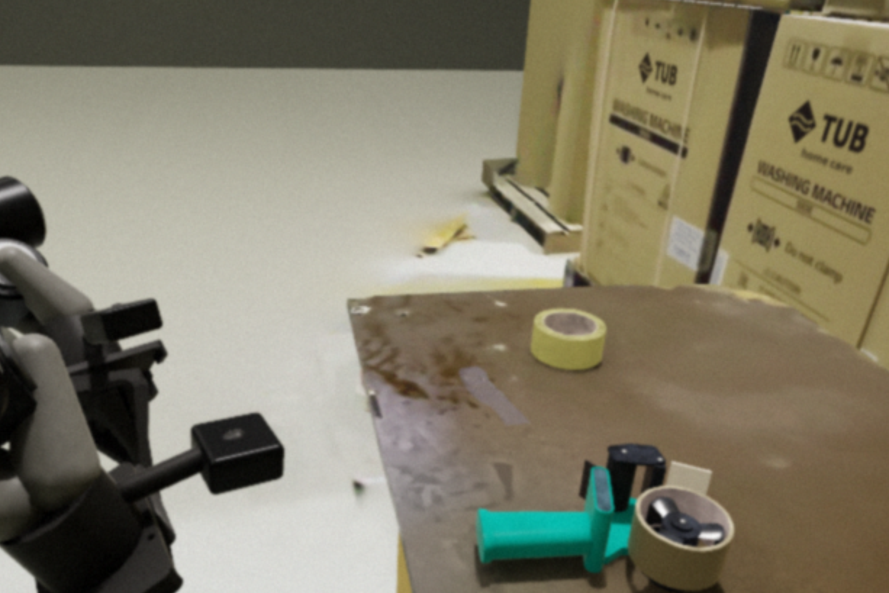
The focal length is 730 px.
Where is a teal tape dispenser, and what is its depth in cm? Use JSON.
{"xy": [550, 537], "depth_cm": 65.9}
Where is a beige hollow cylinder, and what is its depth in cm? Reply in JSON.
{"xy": [651, 550], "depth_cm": 63.3}
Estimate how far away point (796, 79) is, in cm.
165.3
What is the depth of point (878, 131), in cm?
144.6
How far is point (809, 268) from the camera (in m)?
1.63
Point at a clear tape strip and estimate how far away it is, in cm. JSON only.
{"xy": [490, 397], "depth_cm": 93.9}
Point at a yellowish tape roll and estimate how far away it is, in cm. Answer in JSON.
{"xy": [556, 344], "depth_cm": 100.5}
